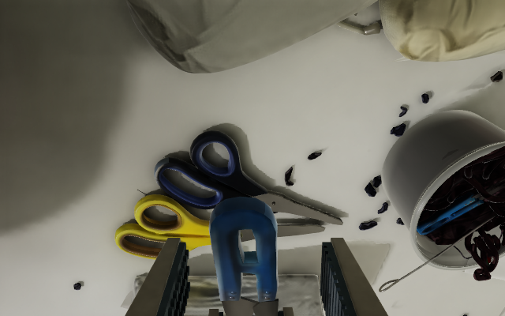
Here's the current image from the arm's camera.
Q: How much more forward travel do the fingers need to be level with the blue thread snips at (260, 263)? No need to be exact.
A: 1 cm forward.
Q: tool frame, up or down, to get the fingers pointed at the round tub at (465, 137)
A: You'd move down.
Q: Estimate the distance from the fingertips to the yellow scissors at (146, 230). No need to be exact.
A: About 31 cm from the yellow scissors at (146, 230).
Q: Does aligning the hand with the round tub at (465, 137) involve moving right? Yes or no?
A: yes
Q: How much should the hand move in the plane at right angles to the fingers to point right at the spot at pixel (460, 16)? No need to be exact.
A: Move 15 cm right and 8 cm up.
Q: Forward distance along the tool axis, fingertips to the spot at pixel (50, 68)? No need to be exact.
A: Something like 22 cm.
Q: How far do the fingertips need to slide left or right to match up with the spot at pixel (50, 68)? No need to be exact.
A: Around 15 cm left.
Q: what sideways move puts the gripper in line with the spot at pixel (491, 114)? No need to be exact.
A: I'd say 24 cm right.
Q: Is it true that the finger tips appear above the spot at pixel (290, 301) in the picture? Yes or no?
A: Yes.
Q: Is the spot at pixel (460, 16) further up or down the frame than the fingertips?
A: The spot at pixel (460, 16) is further up in the frame.
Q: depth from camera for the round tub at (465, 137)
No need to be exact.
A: The depth is 42 cm.
